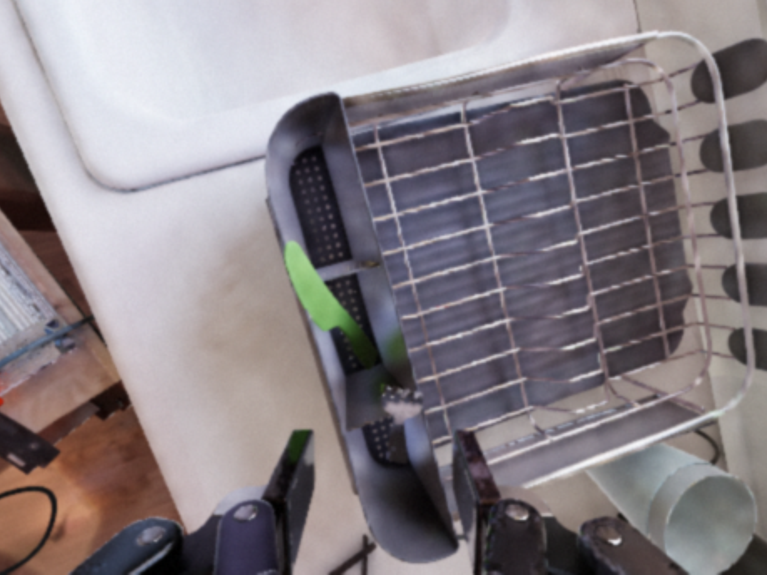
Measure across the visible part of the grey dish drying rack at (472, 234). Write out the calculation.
True size ≈ 33.5 cm
Edges: (554, 51), (642, 449)
Apparent size = √((642 − 554)² + (449 − 51)²) = 408 px
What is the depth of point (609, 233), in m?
0.408
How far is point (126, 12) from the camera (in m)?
0.411
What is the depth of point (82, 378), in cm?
41.4
